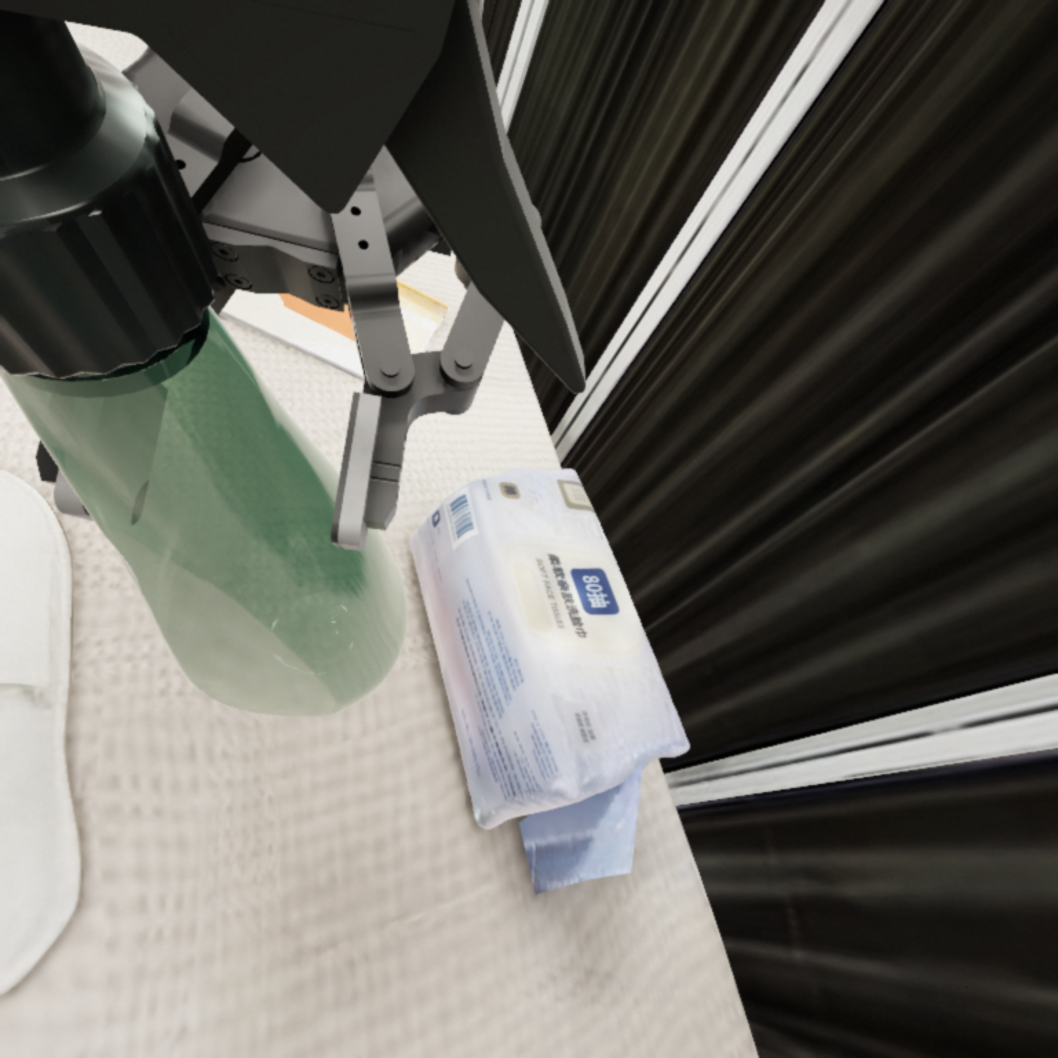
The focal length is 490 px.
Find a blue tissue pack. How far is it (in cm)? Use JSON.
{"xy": [500, 544], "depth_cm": 29.4}
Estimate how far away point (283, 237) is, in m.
0.123
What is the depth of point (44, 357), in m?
0.051
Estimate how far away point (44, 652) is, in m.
0.259
